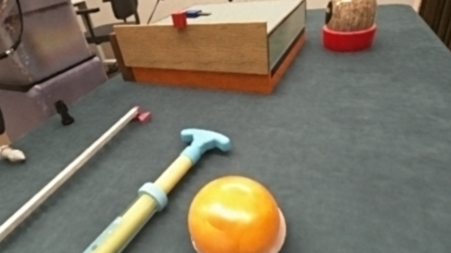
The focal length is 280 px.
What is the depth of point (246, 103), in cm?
47.6
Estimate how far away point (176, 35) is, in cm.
50.6
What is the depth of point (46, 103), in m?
0.653
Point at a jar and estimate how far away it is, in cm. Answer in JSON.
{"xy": [353, 7], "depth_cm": 55.7}
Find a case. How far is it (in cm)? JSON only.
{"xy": [210, 42], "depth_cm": 48.3}
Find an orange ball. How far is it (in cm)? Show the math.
Position in the image: (235, 207)
Endpoints: (202, 189), (266, 252)
Span in pixels = sqrt((266 - 202)**2 + (252 - 189)**2) = 90 px
Actual span ~ 6.9 cm
Depth = focal length * actual span / span in pixels = 280 * 6.9 / 90 = 21.5 cm
